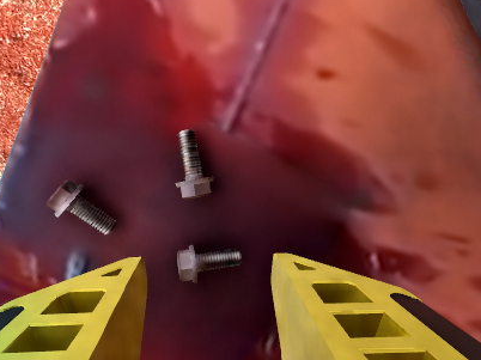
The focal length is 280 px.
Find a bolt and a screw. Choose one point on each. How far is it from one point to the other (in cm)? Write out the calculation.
Bolt: pixel (192, 163), depth: about 8.9 cm
Screw: pixel (59, 203), depth: about 8.7 cm
Gap across the image: about 4.3 cm
Depth gap = 8.9 - 8.7 = 0.2 cm
Total distance = sqrt(gap across the image^2 + depth gap^2) = sqrt(4.3^2 + 0.2^2) = 4.3 cm
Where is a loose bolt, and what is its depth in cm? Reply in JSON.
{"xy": [195, 262], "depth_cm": 9.0}
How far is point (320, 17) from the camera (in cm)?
8.8
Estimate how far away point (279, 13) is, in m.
0.088
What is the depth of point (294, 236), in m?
0.101
